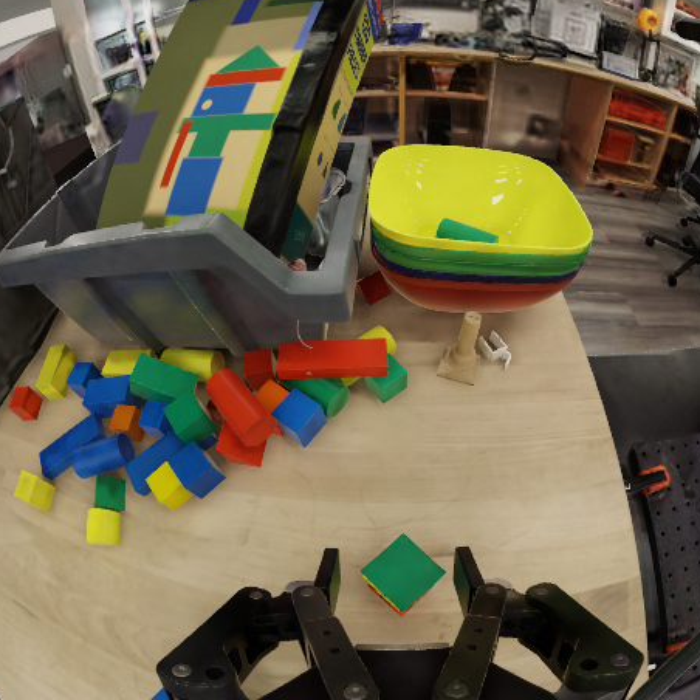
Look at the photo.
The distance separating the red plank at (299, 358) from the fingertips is 175 millimeters.
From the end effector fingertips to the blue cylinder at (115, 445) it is 253 millimeters.
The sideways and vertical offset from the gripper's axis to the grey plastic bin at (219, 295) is 134 millimeters left and 151 millimeters up.
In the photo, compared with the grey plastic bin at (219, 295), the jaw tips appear lower.
